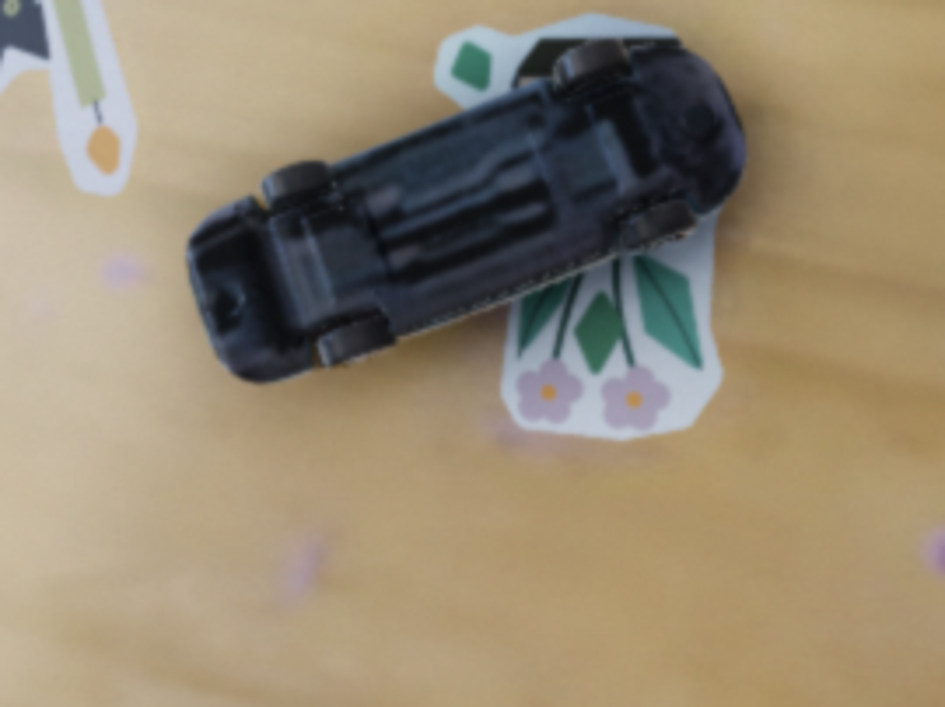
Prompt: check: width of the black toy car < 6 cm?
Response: yes

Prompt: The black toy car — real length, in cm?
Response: 7.4

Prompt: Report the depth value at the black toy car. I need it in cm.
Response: 11.9

